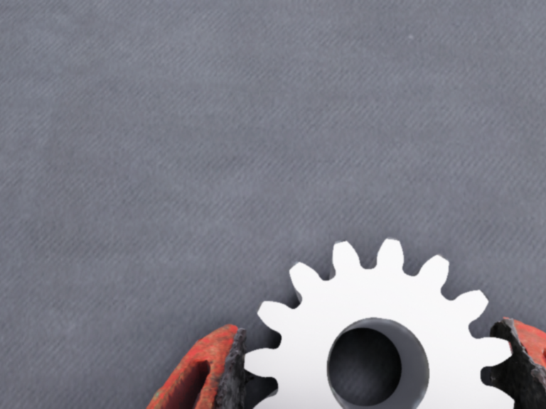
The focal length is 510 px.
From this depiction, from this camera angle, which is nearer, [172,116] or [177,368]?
[177,368]

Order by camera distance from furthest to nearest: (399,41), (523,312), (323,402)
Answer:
(399,41), (523,312), (323,402)

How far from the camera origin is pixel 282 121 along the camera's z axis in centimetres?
12.3

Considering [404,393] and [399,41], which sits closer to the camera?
[404,393]

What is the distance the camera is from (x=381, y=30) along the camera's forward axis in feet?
0.42

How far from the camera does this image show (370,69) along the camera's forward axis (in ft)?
0.41

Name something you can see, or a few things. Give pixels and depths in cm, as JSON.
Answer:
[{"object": "silver planetary gear", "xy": [426, 376], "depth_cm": 7.7}]

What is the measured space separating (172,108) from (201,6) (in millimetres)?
30

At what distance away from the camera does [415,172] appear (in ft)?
0.38

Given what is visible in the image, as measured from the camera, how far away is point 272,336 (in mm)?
109

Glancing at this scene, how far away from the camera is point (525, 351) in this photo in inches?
3.12

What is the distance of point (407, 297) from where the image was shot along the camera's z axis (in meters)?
0.08

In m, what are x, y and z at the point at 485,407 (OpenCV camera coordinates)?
(0.032, 0.031, 0.075)

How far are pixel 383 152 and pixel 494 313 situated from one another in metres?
0.04

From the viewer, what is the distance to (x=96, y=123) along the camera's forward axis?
5.03 inches

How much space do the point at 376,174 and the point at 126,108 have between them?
0.210 ft

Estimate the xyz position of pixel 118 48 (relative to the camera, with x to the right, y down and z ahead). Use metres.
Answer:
(-0.040, -0.041, 0.133)

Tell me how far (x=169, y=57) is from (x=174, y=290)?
60 mm
